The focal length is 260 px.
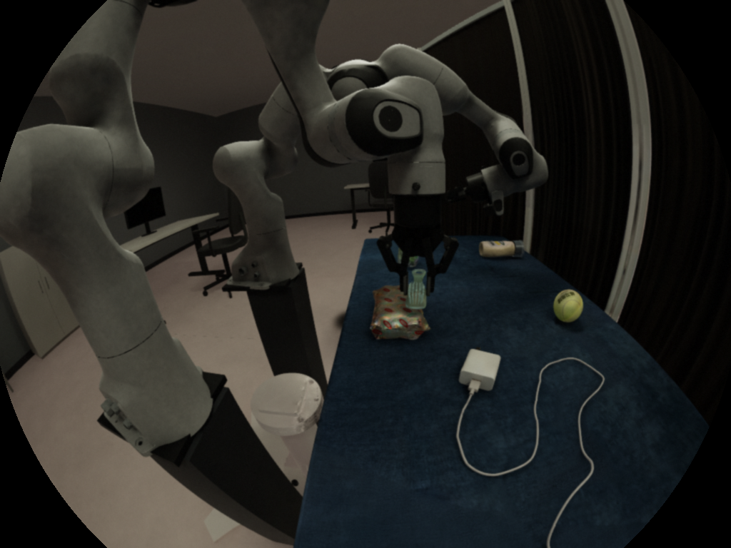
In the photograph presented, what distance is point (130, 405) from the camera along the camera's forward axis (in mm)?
184

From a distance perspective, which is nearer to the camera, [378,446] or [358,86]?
[378,446]

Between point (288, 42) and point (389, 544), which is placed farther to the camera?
point (288, 42)

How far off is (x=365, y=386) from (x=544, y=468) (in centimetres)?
25.8

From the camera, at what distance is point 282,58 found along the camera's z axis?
25.7 cm

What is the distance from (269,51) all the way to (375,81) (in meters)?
0.196

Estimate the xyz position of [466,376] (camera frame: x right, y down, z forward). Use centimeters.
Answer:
(13.6, 13.8, 31.3)

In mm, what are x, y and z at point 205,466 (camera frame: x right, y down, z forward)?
(-214, 258, 234)

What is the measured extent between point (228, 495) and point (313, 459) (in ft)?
0.668

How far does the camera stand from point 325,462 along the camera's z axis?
0.752 feet

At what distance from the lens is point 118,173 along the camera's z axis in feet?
0.556

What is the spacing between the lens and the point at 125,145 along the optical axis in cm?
17.2

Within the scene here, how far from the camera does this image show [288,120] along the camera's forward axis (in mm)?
468

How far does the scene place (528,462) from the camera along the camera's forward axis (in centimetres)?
18.5

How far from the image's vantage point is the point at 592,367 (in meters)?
0.283

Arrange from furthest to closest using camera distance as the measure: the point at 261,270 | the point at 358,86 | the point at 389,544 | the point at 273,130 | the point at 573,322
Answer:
the point at 261,270, the point at 273,130, the point at 573,322, the point at 358,86, the point at 389,544

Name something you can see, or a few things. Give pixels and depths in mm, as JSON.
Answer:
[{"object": "cream sauce bottle", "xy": [502, 247], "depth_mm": 732}, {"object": "white charger block", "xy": [488, 367], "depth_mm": 310}, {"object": "tennis ball", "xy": [570, 299], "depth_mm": 382}, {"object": "brush", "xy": [414, 298], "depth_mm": 427}]

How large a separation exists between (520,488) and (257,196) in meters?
0.723
